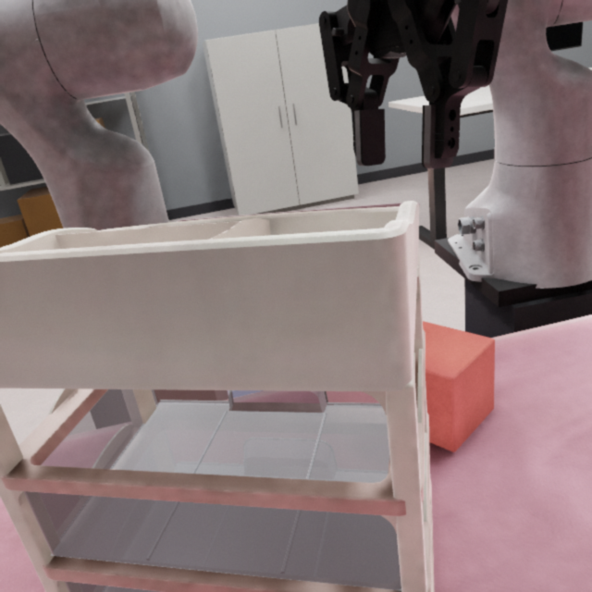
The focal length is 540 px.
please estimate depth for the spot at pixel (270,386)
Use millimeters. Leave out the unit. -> 211
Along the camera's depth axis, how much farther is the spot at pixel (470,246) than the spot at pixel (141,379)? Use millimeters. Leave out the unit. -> 535
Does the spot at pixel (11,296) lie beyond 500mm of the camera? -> No.
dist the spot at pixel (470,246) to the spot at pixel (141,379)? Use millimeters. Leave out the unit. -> 627
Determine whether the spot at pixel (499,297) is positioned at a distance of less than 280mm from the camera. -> No.
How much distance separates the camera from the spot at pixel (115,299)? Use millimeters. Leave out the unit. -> 206
